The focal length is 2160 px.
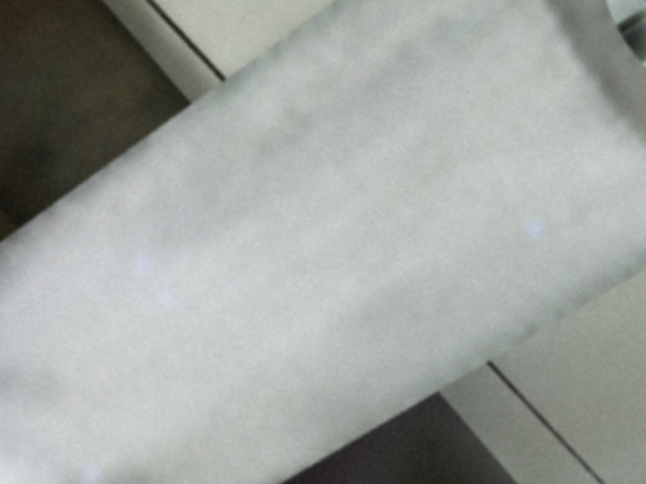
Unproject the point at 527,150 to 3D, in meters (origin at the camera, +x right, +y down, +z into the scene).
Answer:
(0.061, -0.027, 0.641)

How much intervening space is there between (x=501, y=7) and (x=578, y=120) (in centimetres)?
4.1

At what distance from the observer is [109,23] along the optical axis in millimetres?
874

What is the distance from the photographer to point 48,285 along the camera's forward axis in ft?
2.430

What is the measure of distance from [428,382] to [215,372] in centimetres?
7.1

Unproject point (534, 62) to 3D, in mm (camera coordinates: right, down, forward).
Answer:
(62, -53, 632)

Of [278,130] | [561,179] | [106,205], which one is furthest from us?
[106,205]

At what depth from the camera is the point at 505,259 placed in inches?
26.13

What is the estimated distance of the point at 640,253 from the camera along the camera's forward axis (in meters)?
0.670

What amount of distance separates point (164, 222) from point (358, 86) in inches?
3.41

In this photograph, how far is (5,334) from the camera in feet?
2.457

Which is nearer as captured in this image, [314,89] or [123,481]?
[314,89]

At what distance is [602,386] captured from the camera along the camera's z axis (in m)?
0.918

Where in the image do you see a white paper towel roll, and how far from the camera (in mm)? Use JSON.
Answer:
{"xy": [457, 87], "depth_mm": 646}

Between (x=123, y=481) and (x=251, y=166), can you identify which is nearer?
(x=251, y=166)

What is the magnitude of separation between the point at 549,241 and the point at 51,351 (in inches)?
7.18

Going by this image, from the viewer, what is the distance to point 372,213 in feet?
2.188

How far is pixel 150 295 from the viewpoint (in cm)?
71.1
